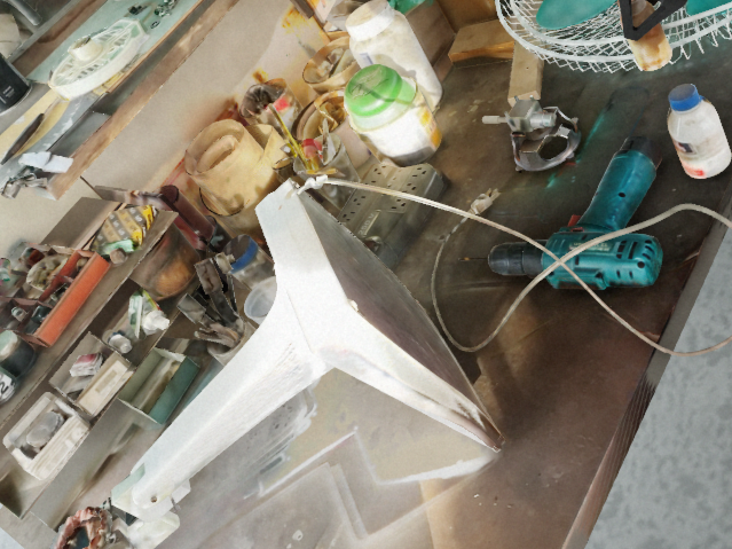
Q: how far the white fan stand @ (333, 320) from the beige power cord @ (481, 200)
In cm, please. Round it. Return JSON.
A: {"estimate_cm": 42}
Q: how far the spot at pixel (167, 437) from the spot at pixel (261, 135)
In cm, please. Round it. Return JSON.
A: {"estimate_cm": 57}
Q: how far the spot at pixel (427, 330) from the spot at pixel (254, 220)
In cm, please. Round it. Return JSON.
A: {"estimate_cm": 44}
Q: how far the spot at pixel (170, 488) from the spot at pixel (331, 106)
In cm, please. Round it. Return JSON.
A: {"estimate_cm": 66}
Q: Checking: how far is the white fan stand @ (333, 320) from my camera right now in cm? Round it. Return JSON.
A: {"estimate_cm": 62}
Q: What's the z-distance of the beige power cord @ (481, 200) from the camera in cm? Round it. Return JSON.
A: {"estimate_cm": 99}
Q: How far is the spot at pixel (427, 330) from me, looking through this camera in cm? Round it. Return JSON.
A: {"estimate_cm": 81}
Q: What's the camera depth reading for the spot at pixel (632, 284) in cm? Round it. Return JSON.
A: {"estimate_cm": 79}
